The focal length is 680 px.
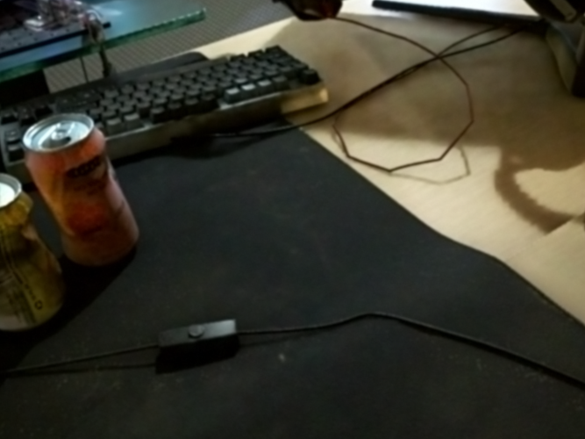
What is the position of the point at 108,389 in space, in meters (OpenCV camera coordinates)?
(-0.131, 0.121, 0.488)

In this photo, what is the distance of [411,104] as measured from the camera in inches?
31.19

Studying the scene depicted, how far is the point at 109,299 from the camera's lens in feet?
1.837

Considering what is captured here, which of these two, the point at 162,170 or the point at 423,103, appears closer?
the point at 162,170

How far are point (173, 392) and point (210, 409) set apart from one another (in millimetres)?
40

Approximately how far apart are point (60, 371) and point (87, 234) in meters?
0.113

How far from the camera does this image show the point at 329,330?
0.501 m

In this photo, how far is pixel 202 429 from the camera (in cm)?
43.3

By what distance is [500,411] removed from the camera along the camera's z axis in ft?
1.418

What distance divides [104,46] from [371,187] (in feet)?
1.948

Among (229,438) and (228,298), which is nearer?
(229,438)

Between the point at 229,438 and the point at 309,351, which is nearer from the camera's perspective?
the point at 229,438

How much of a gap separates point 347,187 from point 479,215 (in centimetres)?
12.7

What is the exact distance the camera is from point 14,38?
106.2cm

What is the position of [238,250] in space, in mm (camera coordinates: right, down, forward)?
(-47, 27, 598)

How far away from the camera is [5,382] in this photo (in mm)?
499

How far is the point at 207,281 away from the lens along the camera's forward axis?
57.0cm

